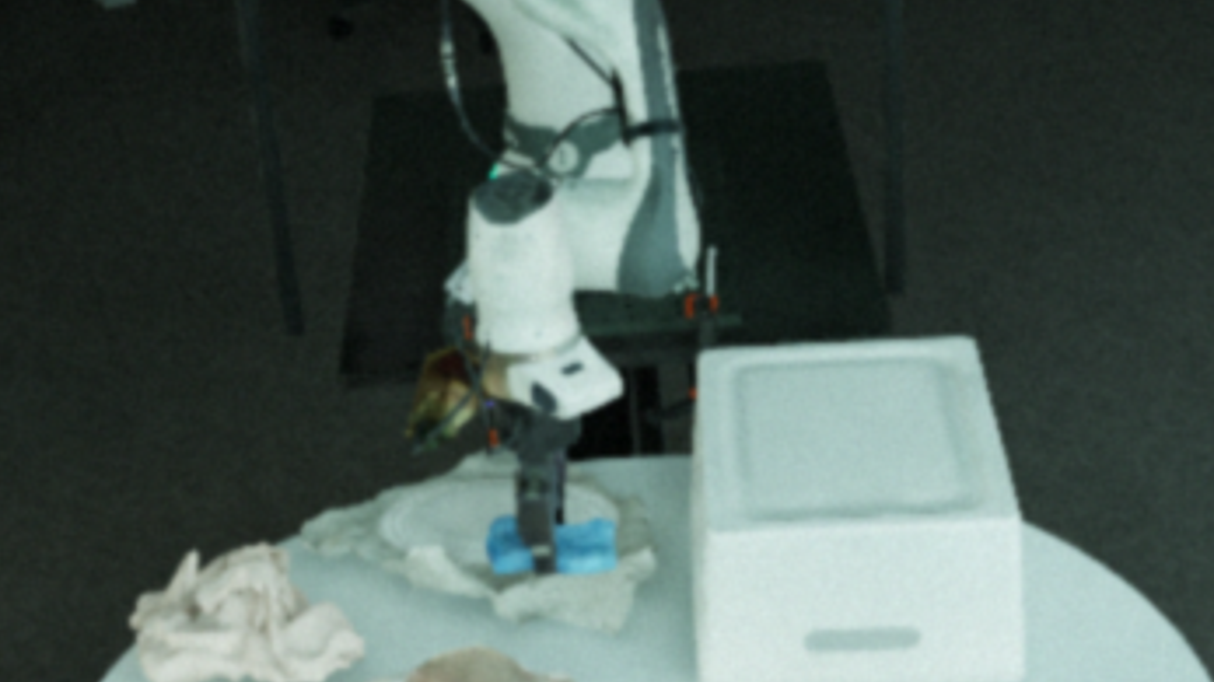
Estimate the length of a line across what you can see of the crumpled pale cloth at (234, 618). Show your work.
Actual size ≈ 17.9 cm
Edges: (138, 629), (338, 608)
Apparent size = sqrt((338 - 138)^2 + (629 - 608)^2) = 201 px
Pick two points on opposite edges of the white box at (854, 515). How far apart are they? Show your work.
Actual size ≈ 28.3 cm
Edges: (693, 522), (1017, 509)
Apparent size = sqrt((1017 - 693)^2 + (522 - 509)^2) = 324 px
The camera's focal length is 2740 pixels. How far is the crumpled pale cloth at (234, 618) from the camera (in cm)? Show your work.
Depth = focal length * actual size / apparent size = 2740 * 17.9 / 201 = 244.0 cm
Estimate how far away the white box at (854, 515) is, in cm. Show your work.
Depth = focal length * actual size / apparent size = 2740 * 28.3 / 324 = 239.3 cm
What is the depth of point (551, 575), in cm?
251.6
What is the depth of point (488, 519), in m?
2.585
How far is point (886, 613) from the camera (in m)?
2.343
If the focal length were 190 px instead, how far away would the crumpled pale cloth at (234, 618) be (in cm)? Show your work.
Depth = focal length * actual size / apparent size = 190 * 17.9 / 201 = 16.9 cm
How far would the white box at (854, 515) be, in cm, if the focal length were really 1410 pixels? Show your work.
Depth = focal length * actual size / apparent size = 1410 * 28.3 / 324 = 123.2 cm
